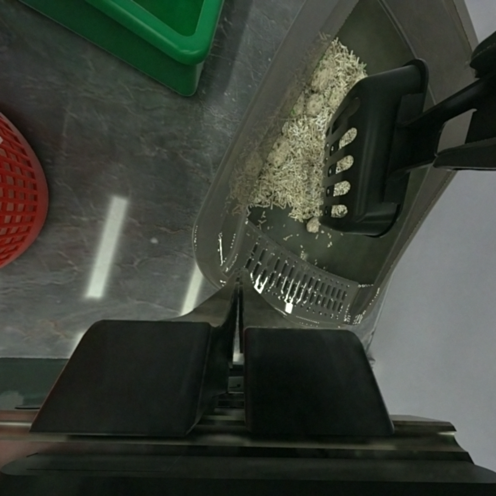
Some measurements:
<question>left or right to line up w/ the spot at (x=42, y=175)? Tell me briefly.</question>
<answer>The spot at (x=42, y=175)? left.</answer>
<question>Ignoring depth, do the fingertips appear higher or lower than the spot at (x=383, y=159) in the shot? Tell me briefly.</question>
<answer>The fingertips are lower in the shot.</answer>
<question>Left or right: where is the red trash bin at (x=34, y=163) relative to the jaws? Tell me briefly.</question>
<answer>Left, judging by the image.</answer>
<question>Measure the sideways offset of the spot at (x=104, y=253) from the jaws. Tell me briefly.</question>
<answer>It comes to 15.1cm left.</answer>
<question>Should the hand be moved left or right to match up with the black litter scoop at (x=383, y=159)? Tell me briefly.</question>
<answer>Right for the black litter scoop.</answer>
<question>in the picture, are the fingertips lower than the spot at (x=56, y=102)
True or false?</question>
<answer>True.</answer>
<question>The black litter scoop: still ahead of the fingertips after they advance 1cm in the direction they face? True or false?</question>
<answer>True.</answer>
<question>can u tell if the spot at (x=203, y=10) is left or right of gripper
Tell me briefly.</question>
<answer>Left, that's it.</answer>
